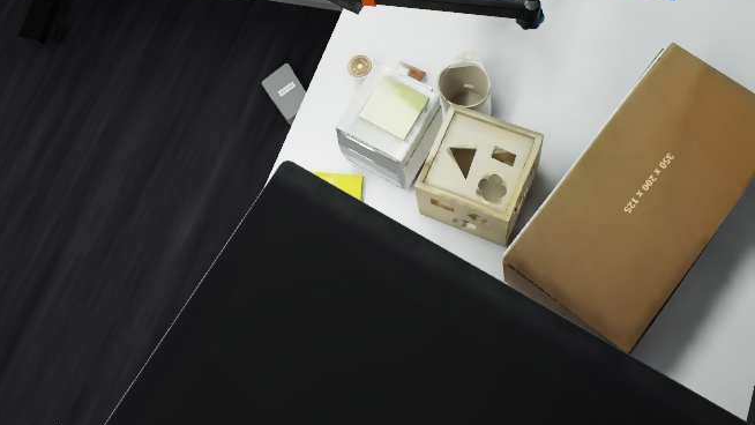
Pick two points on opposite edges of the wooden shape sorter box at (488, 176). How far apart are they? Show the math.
Real size ≈ 15.9 cm
Edge pixels: (429, 153), (527, 192)
Size in pixels = sqrt((527 - 429)^2 + (192 - 153)^2) = 105 px
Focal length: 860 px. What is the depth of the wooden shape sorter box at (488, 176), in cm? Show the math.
Distance = focal length * real size / size in pixels = 860 * 15.9 / 105 = 130.2 cm
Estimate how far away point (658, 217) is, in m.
1.14
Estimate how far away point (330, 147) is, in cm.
142.1
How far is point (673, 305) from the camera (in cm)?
122.5
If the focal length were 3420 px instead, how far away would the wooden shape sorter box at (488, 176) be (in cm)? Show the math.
Distance = focal length * real size / size in pixels = 3420 * 15.9 / 105 = 517.9 cm
